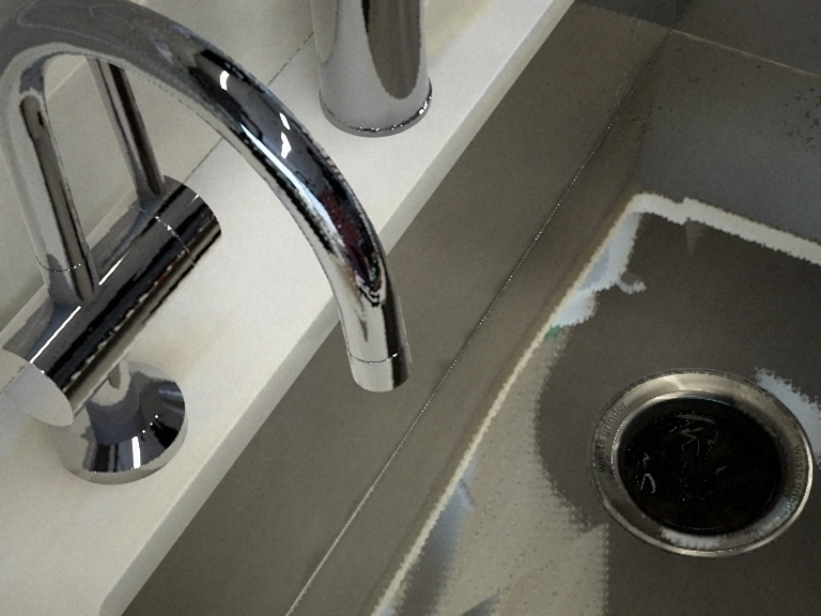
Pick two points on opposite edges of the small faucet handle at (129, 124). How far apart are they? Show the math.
Actual span ≈ 1.1 cm
Edges: (113, 131), (143, 120)
Span in pixels = √((143 - 113)² + (131 - 120)²) = 32 px
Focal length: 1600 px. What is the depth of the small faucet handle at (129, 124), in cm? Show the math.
Distance = focal length × actual span / span in pixels = 1600 × 1.1 / 32 = 55.0 cm
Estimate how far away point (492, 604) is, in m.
0.751
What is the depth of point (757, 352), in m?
0.838
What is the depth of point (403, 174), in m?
0.692
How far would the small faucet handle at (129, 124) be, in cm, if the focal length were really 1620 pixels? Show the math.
Distance = focal length × actual span / span in pixels = 1620 × 1.1 / 32 = 55.7 cm
